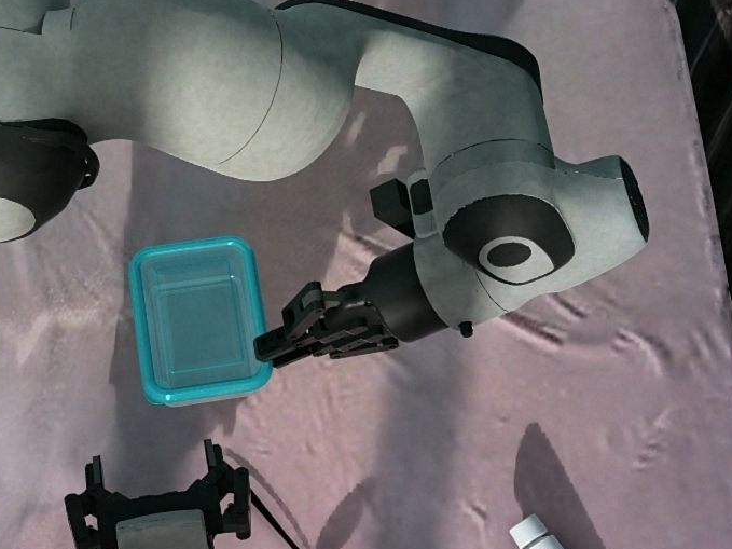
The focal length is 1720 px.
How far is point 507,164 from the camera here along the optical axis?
1.22 m

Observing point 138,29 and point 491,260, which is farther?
point 491,260

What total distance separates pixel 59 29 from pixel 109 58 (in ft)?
0.15

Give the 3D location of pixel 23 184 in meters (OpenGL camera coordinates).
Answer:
(-0.200, 0.052, -1.003)

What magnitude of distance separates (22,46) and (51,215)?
0.10 metres

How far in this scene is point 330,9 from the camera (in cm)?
115.5

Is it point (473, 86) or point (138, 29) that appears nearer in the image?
point (138, 29)

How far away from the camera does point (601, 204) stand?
126.0 centimetres

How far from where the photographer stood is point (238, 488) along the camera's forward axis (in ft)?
4.50

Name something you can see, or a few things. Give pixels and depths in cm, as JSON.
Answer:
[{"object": "turquoise-rimmed lid", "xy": [183, 337], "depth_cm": 144.6}]

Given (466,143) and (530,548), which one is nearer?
(466,143)

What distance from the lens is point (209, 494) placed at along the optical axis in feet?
4.16

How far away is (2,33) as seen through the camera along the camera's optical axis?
101.8 cm

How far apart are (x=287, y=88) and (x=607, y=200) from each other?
31.1 cm

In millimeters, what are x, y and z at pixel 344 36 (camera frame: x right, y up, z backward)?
(-14, 158, -1136)

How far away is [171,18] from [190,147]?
8.6 cm

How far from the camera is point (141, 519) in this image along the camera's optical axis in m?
1.24

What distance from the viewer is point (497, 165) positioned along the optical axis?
4.003 feet
